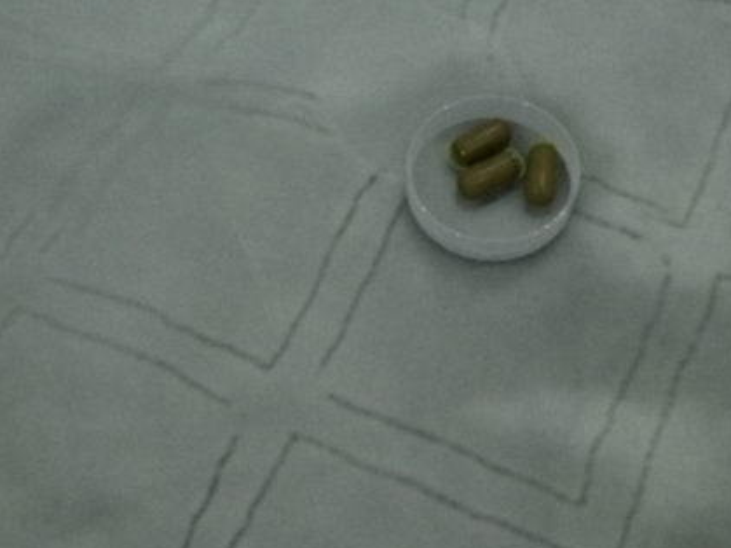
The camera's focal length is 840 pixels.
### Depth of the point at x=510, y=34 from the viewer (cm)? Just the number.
36.1

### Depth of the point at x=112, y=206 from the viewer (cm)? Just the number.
35.4

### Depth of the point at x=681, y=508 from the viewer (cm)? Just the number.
29.2

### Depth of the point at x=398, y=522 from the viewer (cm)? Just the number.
29.4

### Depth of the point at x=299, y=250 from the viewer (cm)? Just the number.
32.6

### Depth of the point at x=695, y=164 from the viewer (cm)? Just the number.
33.5

